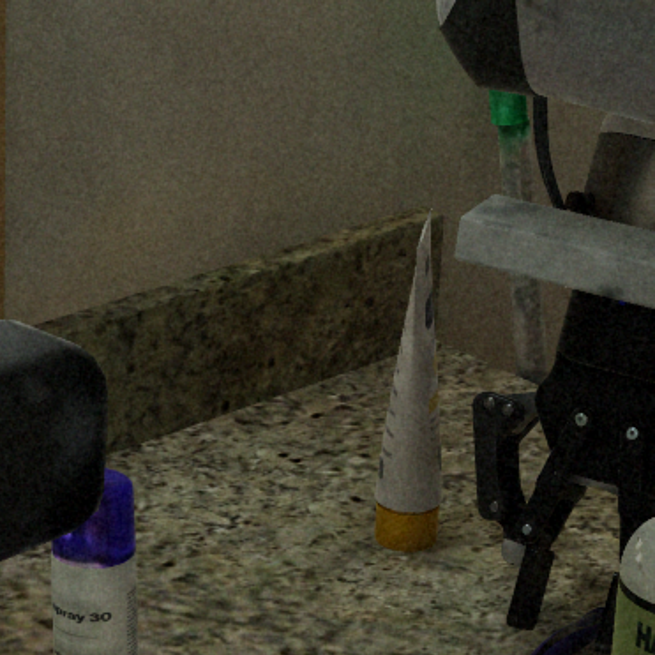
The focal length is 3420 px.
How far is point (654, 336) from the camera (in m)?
1.515
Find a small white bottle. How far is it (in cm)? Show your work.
Pixel: (101, 606)
Edge pixels: (52, 643), (137, 641)
Size in pixels = sqrt((137 - 52)^2 + (643 - 641)^2) = 85 px
Real size ≈ 3.7 cm
Depth = focal length * real size / size in pixels = 3420 * 3.7 / 85 = 148.9 cm
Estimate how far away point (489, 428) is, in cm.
156.9
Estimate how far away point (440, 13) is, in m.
1.456
